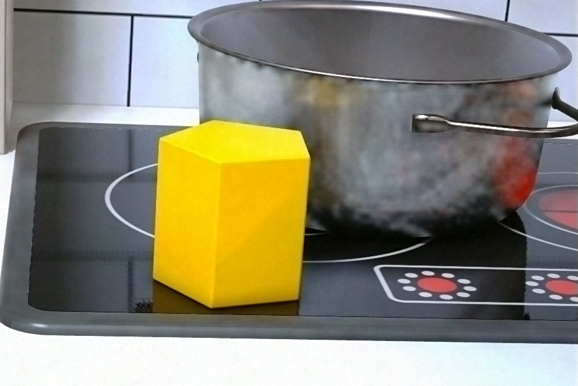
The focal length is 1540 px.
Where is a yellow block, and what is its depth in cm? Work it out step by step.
Location: (257, 192)
Edges: (156, 211), (305, 218)
Size in the image = √((305 - 156)² + (218 - 211)²) = 149 px
Physical size ≈ 4.0 cm
Distance = focal length · physical size / size in the image = 1540 · 4.0 / 149 = 41.3 cm
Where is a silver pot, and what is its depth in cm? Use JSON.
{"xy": [429, 137], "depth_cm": 44.2}
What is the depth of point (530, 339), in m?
0.401
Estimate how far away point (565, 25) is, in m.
0.613
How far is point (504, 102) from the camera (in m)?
0.449
